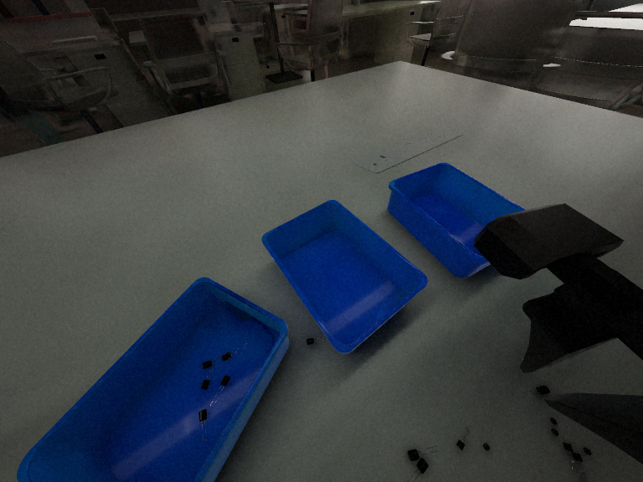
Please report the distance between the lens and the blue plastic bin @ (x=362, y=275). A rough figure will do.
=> From the viewpoint of this photo, the blue plastic bin @ (x=362, y=275) is 28 centimeters away.
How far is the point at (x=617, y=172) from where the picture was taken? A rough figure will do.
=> The range from the camera to the point at (x=617, y=172) is 39 centimeters.
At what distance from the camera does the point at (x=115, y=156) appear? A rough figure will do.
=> The point at (x=115, y=156) sits 52 centimeters from the camera.
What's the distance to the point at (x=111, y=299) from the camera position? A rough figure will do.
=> From where the picture was taken, the point at (x=111, y=299) is about 27 centimeters away.
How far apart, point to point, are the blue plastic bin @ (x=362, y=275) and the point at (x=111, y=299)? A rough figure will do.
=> The blue plastic bin @ (x=362, y=275) and the point at (x=111, y=299) sit about 34 centimeters from each other.
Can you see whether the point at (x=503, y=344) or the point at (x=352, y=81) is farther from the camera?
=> Between the point at (x=503, y=344) and the point at (x=352, y=81), the greater distance from the camera belongs to the point at (x=352, y=81).
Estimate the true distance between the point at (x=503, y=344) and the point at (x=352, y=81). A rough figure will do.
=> The real-world distance between the point at (x=503, y=344) and the point at (x=352, y=81) is approximately 98 centimeters.
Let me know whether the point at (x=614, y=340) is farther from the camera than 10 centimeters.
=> Yep
